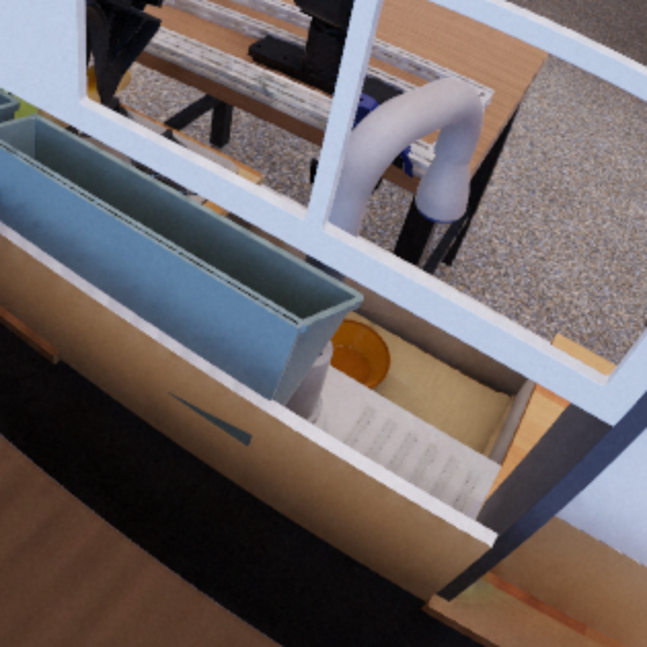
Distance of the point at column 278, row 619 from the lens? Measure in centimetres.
61.2
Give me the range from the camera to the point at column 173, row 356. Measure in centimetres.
39.4
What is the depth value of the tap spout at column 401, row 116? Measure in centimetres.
32.7
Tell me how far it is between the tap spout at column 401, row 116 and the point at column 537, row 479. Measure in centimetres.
20.2
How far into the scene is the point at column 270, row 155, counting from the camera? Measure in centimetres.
155.5
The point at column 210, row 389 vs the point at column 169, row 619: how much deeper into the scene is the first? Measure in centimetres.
14.8
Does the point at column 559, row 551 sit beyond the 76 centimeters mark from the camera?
no
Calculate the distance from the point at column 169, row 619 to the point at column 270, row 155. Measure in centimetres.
140.6
